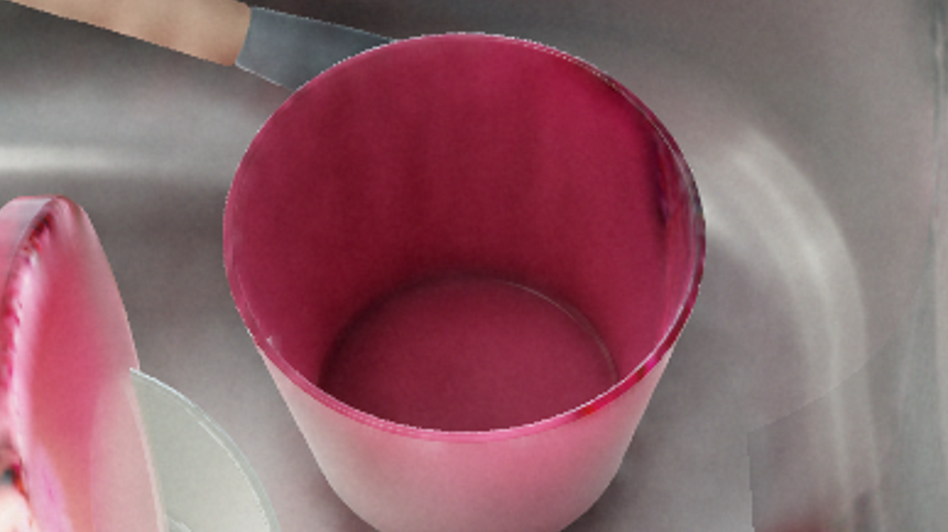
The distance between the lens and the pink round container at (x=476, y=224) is 0.413 meters.
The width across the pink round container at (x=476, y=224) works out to 0.090 meters.
